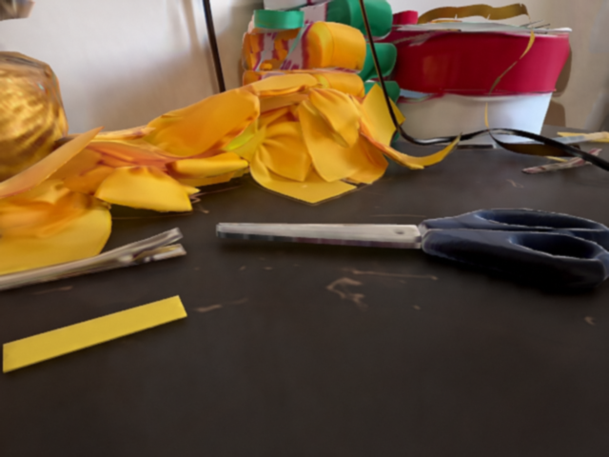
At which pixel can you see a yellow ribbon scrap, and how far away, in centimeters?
[148,315], 11.4 centimeters

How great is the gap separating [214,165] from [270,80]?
8.3 centimetres

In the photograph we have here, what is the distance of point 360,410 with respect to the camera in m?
0.087

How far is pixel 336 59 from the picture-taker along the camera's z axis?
0.285 m

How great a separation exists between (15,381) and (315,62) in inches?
10.31

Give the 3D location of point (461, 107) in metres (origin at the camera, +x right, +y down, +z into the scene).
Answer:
(0.126, -0.098, 0.334)

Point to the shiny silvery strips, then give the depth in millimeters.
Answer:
(34, 276), 129 millimeters

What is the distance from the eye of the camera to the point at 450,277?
0.140 m

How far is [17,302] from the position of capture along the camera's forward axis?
12.1 centimetres

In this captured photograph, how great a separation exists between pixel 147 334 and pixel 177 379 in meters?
0.020

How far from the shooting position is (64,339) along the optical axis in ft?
0.340

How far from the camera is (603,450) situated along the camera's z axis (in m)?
0.079

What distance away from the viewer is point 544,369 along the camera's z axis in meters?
0.099

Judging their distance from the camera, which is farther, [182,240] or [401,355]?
[182,240]

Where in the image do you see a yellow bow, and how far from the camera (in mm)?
[382, 123], 297 mm

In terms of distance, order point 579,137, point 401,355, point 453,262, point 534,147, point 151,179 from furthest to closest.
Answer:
point 579,137 > point 534,147 > point 151,179 > point 453,262 > point 401,355

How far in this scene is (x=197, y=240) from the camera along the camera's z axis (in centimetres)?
16.3

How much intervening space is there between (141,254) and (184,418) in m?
0.077

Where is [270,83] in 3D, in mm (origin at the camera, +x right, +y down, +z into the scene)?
(-20, -88, 252)

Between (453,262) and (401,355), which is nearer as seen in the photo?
(401,355)

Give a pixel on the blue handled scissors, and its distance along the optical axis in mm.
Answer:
[484, 244], 143 mm
